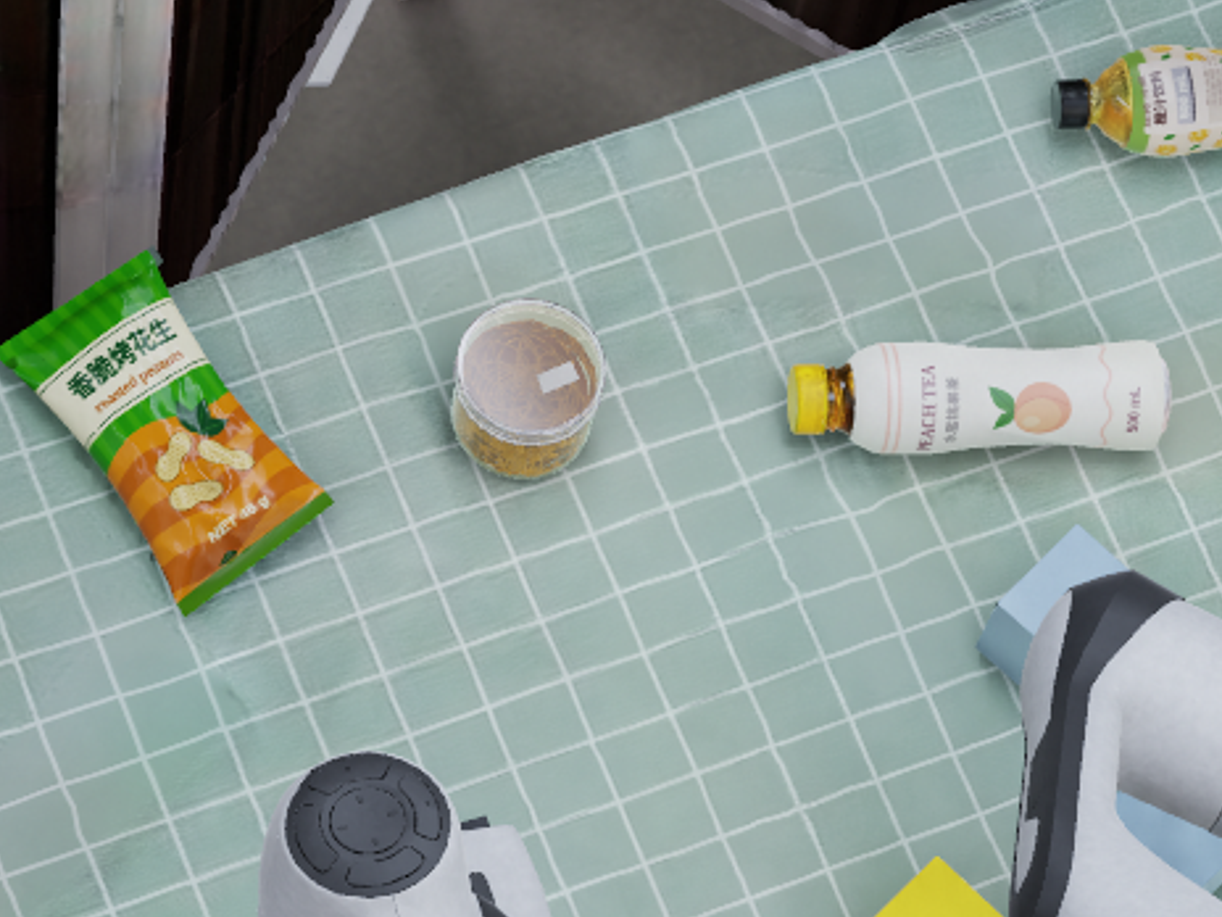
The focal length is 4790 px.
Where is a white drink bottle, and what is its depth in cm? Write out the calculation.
Position in the image: (1020, 396)
Opposite edges: (829, 398), (1171, 395)
Apparent size = sqrt((1171 - 829)**2 + (398 - 395)**2) = 342 px
Physical size ~ 19.7 cm
Depth = focal length * physical size / apparent size = 4790 * 19.7 / 342 = 275.9 cm
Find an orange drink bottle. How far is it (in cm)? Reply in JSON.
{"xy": [1146, 96], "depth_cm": 282.3}
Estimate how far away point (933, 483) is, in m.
2.777
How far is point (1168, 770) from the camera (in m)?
2.258
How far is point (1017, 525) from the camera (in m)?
2.774
